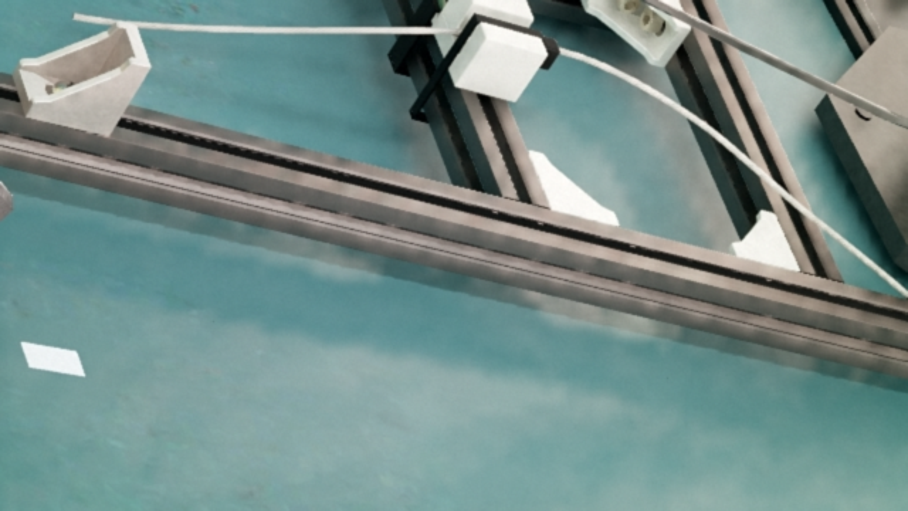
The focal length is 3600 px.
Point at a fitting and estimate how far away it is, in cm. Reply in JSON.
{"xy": [94, 68], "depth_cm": 106.2}
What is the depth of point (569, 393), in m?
1.158
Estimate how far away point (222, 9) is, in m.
1.224
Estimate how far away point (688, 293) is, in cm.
118.4
